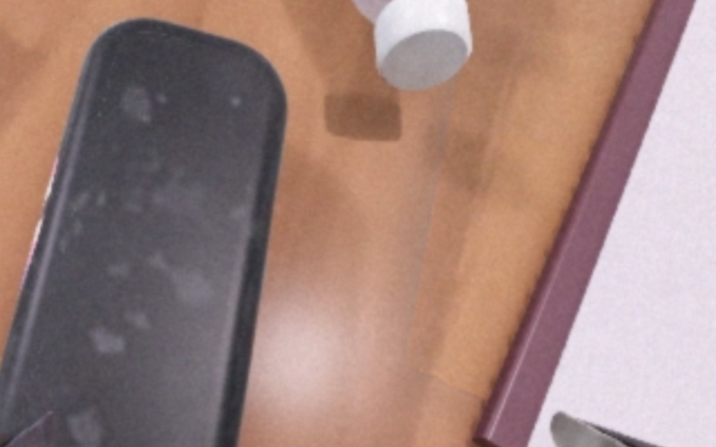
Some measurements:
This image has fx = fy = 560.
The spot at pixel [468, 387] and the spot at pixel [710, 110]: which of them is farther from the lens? spot at pixel [710, 110]
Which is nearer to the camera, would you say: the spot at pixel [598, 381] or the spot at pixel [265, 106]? spot at pixel [265, 106]
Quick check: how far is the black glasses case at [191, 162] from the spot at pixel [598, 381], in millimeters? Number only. 156
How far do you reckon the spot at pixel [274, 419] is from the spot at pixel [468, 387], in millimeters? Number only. 71
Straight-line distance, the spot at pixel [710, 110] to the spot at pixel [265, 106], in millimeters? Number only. 208
